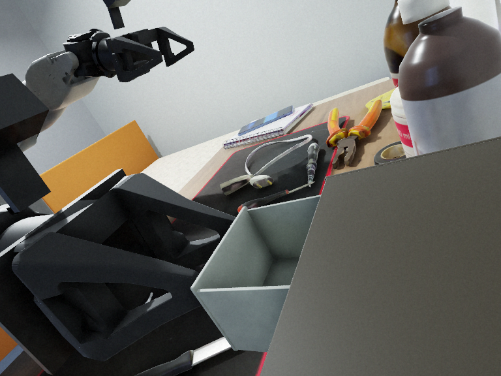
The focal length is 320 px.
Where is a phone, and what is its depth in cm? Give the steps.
Position in the image: (255, 126)
Edge pixels: (238, 132), (293, 108)
Size in pixels = sqrt((293 - 238)^2 + (132 - 108)^2) = 60 px
Physical size ≈ 16.7 cm
Depth = focal length * physical size / size in pixels = 320 * 16.7 / 60 = 89.1 cm
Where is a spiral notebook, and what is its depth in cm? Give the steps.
Position in the image: (276, 126)
Edge pixels: (225, 149), (305, 114)
Size in pixels = sqrt((305 - 225)^2 + (149 - 114)^2) = 87 px
Physical size ≈ 23.6 cm
Depth = focal length * physical size / size in pixels = 320 * 23.6 / 87 = 86.8 cm
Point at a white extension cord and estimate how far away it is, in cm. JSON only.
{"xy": [255, 180], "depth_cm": 54.3}
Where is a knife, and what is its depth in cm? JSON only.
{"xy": [204, 353], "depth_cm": 28.3}
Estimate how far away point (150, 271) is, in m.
0.126
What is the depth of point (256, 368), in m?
0.253
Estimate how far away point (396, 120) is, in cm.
32.7
